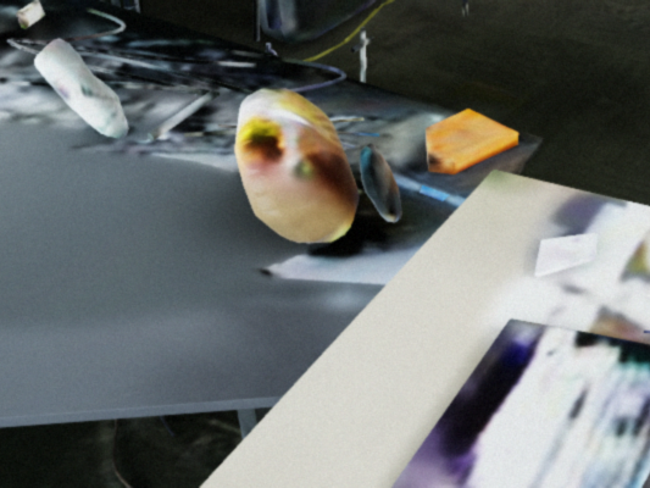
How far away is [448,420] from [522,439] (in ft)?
0.318

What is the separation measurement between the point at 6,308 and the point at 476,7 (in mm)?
2441

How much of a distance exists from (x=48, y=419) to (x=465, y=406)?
70.9 cm

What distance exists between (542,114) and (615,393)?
1983mm

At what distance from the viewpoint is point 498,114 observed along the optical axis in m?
3.208

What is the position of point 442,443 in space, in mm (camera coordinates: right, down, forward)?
(148, 251, 1282)

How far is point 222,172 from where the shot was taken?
6.949 ft

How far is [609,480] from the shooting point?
122.4 centimetres

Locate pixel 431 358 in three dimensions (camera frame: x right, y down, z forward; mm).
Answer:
(148, 159, 1420)

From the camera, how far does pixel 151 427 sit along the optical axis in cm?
231.5

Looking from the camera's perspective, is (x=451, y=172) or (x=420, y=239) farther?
(x=451, y=172)

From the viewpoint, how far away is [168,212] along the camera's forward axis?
2024 mm

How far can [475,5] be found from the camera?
377.6 centimetres

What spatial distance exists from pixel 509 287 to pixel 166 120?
104.9 centimetres

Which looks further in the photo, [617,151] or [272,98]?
[617,151]

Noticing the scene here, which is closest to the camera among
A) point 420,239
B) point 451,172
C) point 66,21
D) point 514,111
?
point 420,239

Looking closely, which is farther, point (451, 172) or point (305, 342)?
point (451, 172)

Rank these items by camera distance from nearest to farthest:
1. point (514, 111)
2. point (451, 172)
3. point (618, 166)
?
point (451, 172)
point (618, 166)
point (514, 111)

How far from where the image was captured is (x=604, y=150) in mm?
3019

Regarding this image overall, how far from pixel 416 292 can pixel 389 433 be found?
0.276m

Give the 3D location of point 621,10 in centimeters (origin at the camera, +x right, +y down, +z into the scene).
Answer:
(106.8, -84.1, 367.1)

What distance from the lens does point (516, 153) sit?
2.101m

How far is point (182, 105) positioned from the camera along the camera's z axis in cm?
233.3
